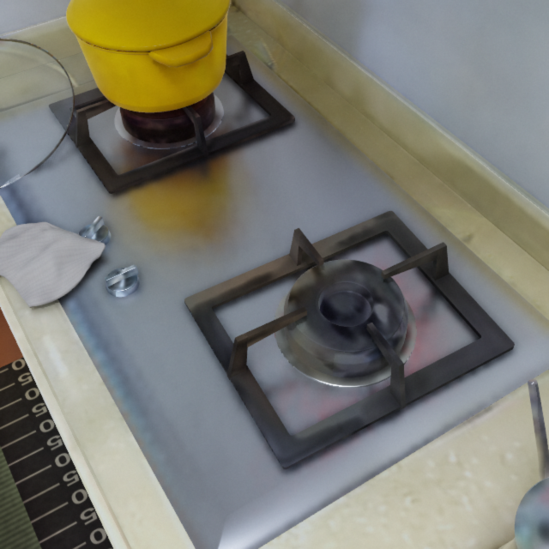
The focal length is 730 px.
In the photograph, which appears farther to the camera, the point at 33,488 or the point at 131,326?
the point at 33,488

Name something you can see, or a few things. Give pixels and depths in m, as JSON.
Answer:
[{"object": "light grey dish cloth", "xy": [41, 262], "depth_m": 0.862}, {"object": "pan support", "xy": [274, 427], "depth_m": 0.724}, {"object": "yellow pot", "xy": [124, 82], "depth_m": 0.942}]

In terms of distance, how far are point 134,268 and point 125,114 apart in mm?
290

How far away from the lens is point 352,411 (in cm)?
73.3

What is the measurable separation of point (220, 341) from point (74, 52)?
66.5 centimetres

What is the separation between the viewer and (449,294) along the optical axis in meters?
0.830

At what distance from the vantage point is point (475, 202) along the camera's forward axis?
93.8 centimetres

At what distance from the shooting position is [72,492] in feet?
5.124

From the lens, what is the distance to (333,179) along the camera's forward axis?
977 millimetres

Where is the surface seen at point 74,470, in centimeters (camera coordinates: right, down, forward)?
(-43.6, 42.6, 159.6)

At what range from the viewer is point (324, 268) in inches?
32.19

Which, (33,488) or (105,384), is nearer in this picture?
(105,384)

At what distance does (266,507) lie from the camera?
0.676 metres

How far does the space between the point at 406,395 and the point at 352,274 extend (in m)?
0.147

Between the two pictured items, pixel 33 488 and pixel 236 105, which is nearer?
pixel 236 105

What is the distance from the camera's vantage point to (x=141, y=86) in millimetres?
941

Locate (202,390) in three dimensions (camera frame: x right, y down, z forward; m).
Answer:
(-0.074, 0.121, 0.762)

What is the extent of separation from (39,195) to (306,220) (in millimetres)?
357
